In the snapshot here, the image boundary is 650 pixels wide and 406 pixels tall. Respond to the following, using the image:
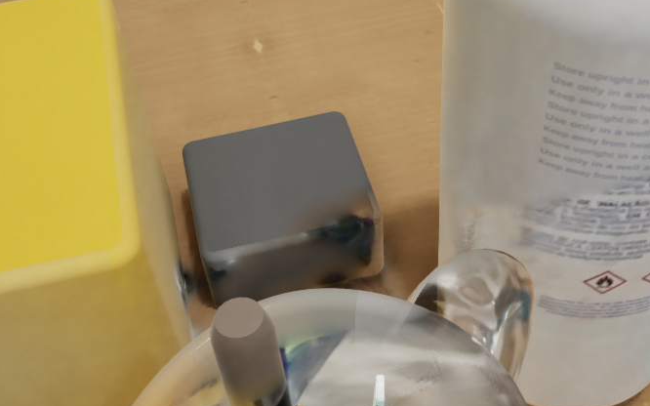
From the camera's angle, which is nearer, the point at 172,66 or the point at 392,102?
the point at 392,102

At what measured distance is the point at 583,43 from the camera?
152mm

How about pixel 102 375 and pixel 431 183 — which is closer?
pixel 102 375

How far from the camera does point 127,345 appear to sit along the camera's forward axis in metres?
0.223

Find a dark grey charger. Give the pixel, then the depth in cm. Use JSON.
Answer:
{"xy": [281, 192], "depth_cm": 30.2}

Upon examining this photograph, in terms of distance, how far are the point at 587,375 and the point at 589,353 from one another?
0.014 metres

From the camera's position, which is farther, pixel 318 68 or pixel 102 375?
pixel 318 68

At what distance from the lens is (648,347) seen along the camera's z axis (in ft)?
0.792

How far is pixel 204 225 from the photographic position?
294mm

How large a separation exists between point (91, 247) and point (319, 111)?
198 mm

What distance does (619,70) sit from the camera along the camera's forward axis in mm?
153

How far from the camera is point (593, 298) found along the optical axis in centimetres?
21.3

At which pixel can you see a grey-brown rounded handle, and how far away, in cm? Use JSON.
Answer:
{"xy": [243, 347], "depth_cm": 12.7}

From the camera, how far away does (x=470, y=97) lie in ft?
0.612

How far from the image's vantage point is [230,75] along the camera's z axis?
401 millimetres

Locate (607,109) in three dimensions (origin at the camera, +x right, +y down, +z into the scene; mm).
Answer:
(56, -19, 161)

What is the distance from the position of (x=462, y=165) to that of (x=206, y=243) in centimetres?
11.5

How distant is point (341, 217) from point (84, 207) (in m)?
0.109

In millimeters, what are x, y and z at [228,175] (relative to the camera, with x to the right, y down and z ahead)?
(-37, -11, 310)
